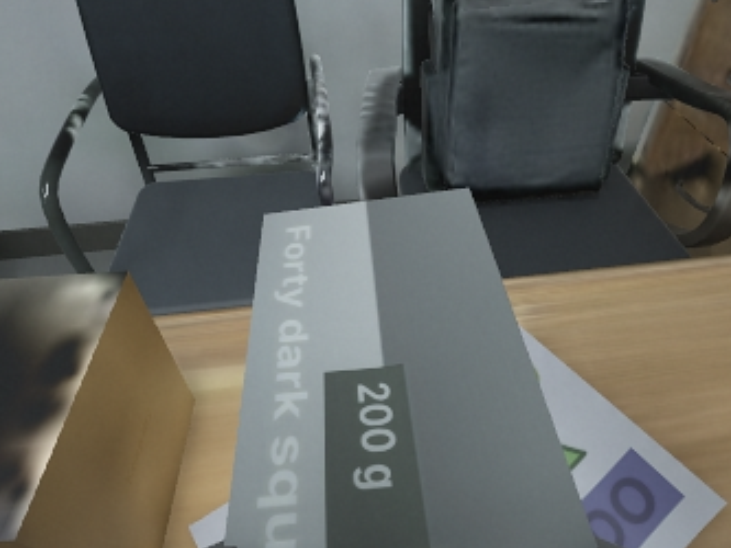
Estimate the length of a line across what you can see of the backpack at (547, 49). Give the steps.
Actual size ≈ 32.6 cm
Edge pixels: (428, 49), (625, 49)
Size in pixels = 625 − 428 = 197 px
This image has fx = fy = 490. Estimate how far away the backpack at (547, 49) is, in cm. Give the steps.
Depth = focal length × actual size / size in pixels = 490 × 32.6 / 197 = 81.1 cm
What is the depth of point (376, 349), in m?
0.114
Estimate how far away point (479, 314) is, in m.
0.120
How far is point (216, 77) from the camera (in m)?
0.975
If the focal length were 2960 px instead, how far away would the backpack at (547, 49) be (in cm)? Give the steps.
Depth = focal length × actual size / size in pixels = 2960 × 32.6 / 197 = 489.8 cm
